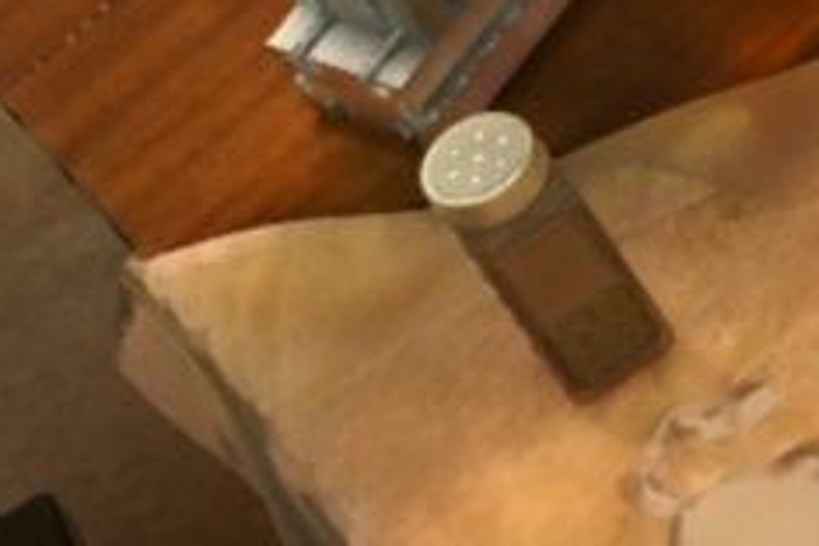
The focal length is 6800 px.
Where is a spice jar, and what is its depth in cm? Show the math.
Position in the image: (554, 264)
Opposite edges: (453, 126), (631, 377)
Size in the image = √((631 - 453)² + (377 - 126)²) = 308 px
True size ≈ 11.5 cm
Depth = focal length × true size / size in the image = 6800 × 11.5 / 308 = 253.9 cm
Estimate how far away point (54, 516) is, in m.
3.50
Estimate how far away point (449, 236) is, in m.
2.55
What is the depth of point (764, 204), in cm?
247.3
